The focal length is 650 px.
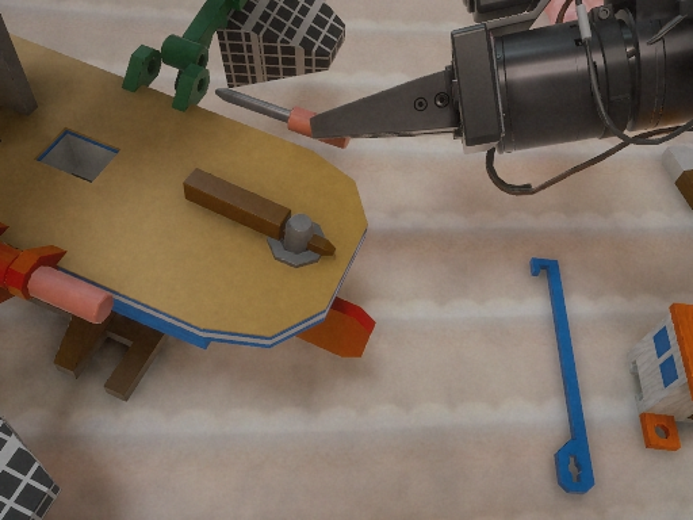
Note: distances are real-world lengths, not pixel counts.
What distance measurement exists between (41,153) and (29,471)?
14.9 cm

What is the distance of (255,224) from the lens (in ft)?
0.967

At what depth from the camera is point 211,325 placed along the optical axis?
274mm

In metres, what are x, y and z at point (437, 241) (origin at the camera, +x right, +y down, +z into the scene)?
(0.069, -0.014, 0.486)

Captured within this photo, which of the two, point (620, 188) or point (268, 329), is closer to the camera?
point (268, 329)

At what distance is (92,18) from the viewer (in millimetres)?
581

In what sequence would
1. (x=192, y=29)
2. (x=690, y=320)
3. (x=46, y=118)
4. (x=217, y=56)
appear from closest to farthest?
(x=46, y=118), (x=192, y=29), (x=690, y=320), (x=217, y=56)

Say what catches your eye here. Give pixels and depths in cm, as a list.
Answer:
- brown handle (214,187): 29.6 cm
- long thin blue bar (570,450): 39.9 cm

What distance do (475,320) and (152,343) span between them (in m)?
0.217

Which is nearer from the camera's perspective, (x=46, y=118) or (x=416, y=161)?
(x=46, y=118)

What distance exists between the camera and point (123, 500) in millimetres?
360

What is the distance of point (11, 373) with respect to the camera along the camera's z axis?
1.276 feet

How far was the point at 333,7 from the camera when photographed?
63.0 centimetres

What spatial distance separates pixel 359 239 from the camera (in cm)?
30.9

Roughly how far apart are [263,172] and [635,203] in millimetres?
350

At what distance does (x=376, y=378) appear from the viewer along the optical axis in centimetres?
41.7

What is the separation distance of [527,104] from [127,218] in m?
0.192

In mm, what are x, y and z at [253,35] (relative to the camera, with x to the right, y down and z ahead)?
(-56, -136, 394)
